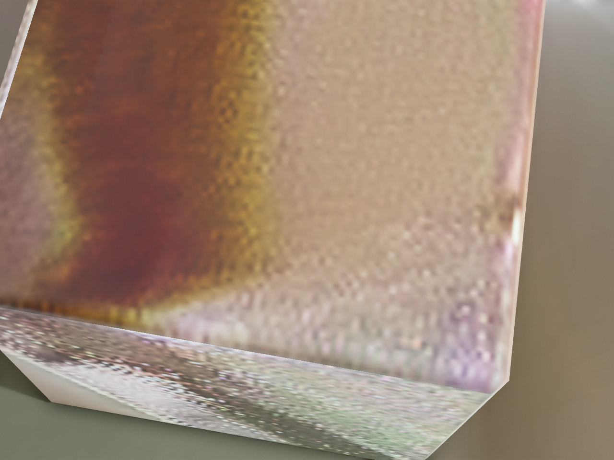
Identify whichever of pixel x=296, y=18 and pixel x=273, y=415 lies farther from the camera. pixel x=273, y=415
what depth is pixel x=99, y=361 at approximately 0.275m
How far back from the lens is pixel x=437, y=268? approximately 0.242m
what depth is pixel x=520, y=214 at approximately 0.251m
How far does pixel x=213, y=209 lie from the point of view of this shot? approximately 0.245m
